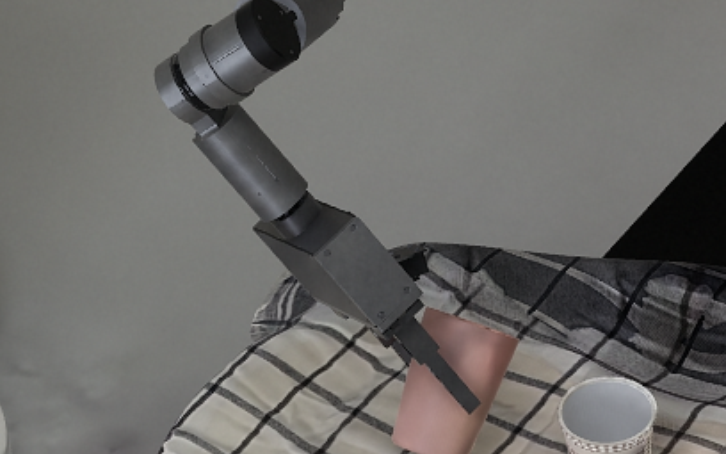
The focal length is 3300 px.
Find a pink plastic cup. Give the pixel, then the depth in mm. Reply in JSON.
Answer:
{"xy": [440, 415], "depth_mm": 2452}

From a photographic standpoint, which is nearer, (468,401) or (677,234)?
(468,401)

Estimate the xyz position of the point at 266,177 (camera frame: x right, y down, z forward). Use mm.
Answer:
(-70, -36, 2395)

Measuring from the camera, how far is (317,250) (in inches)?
92.92

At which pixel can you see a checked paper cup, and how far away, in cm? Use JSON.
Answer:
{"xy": [607, 426], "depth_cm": 247.3}

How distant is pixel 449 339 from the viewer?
245.0cm

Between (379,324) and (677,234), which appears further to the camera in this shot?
(677,234)

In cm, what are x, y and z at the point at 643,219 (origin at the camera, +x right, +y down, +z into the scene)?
(25.2, -0.6, 296.9)

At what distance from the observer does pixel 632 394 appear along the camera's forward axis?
8.031 feet

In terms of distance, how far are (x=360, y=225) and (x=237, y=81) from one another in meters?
0.135

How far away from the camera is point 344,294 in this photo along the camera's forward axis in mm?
2378

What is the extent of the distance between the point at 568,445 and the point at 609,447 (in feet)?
0.141

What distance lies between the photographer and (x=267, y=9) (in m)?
2.352

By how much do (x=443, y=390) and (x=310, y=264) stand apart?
146 mm

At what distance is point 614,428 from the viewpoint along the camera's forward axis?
2.473 metres

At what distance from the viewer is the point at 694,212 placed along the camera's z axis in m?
2.969

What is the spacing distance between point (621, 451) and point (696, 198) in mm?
618

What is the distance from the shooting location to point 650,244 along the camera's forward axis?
2942mm
